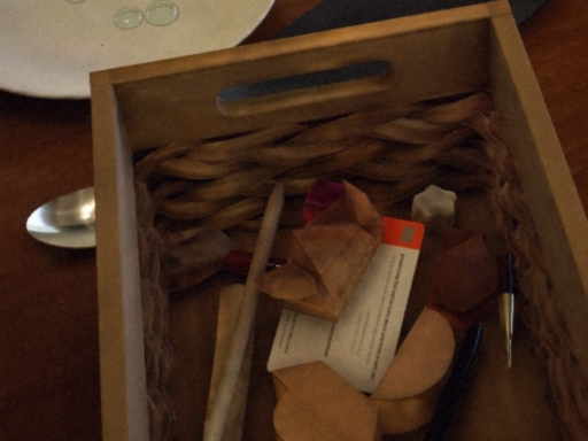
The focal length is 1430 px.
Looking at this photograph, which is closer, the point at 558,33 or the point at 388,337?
the point at 388,337

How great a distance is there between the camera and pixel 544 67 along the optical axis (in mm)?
823

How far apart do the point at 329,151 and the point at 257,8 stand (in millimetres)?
165

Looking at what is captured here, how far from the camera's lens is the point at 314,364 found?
25.11 inches

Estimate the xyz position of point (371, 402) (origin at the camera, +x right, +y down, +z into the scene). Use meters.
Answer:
(0.033, 0.079, 0.619)

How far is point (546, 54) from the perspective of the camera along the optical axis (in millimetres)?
831

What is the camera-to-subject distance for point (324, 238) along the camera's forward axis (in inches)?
25.57

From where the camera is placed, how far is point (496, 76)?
25.69 inches

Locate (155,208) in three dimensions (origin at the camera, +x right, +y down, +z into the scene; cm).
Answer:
(-6.8, -0.6, 70.0)

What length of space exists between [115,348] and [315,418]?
11.3cm

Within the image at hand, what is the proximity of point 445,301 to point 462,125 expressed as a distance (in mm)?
90

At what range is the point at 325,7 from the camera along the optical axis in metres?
0.84

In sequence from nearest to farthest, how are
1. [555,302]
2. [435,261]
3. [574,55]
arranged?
[555,302] → [435,261] → [574,55]

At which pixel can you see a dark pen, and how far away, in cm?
[461,377], 63.4 cm

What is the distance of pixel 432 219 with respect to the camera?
70.0cm

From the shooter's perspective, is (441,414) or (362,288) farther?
(362,288)

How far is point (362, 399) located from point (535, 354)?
84 mm

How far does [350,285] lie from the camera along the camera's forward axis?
654 millimetres

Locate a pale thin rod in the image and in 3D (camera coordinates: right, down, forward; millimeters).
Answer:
(241, 340), at (-24, 54, 645)
